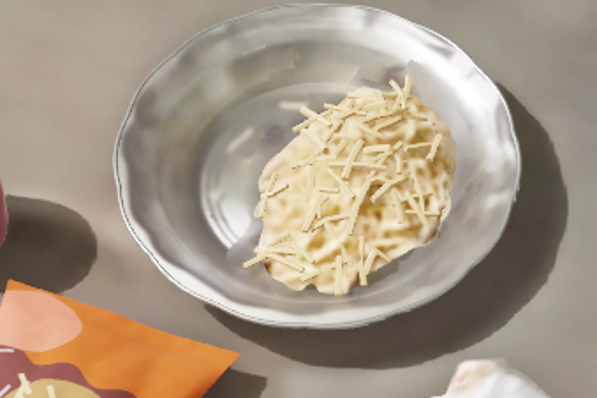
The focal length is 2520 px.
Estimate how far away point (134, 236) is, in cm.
111.5
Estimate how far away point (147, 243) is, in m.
1.114
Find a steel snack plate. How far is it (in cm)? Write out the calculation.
Position in the image: (312, 58)
Edges: (112, 165), (523, 165)
Apparent size = 523 - 112 = 411 px
Real size ~ 18.5 cm
Distance from the camera = focal length * real size / apparent size = 2520 * 18.5 / 411 = 113.4 cm
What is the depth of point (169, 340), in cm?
110.0
